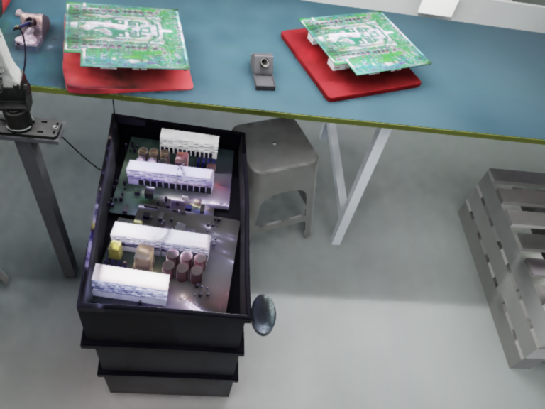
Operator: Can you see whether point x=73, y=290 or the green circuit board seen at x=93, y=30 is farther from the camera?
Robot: Point x=73, y=290
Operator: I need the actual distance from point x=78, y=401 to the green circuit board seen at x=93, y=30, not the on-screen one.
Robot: 121 cm
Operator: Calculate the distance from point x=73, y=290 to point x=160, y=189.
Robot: 64 cm
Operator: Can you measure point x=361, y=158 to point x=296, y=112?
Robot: 111 cm
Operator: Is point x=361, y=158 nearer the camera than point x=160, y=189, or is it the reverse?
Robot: Point x=160, y=189
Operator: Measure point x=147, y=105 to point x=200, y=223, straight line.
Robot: 134 cm
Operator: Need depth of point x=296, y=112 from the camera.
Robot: 152 cm
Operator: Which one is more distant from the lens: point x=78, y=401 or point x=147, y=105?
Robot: Point x=147, y=105
